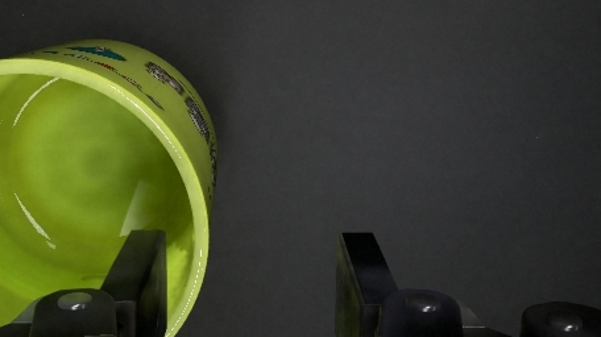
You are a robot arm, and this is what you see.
How far is the surface at x=268, y=115 from where the picture was taken (cm)? No need to be exact.
28
i need the depth for the surface at x=132, y=36
Use cm. No need to be exact.
27
What's the distance from my viewpoint to the surface at x=219, y=132 (cm)? No need to be exact.
28
The surface at x=314, y=15 — depth (cm)? No need to be exact.
28
